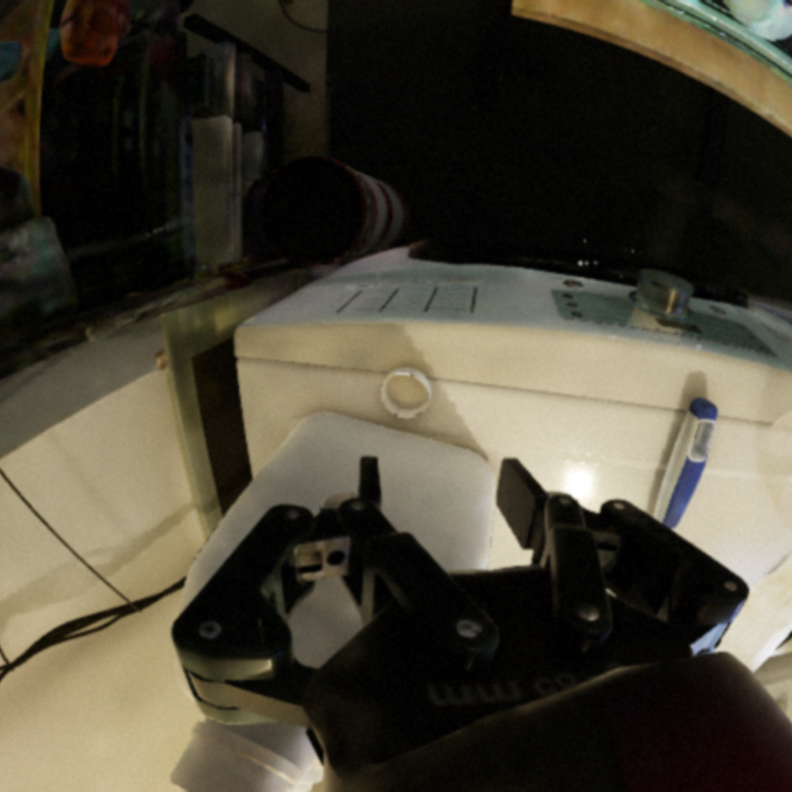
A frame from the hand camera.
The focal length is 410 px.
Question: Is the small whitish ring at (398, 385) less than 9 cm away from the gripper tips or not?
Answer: No

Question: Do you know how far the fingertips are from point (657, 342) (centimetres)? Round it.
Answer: 19 cm

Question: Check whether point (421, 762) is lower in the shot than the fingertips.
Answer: Yes

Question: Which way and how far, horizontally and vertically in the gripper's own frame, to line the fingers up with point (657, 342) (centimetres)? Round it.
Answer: Right: 16 cm / up: 5 cm

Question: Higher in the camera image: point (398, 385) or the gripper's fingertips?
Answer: Point (398, 385)

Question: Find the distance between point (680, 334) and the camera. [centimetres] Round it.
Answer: 23 cm

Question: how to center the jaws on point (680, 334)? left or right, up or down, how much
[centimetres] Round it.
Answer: Right: 19 cm / up: 6 cm

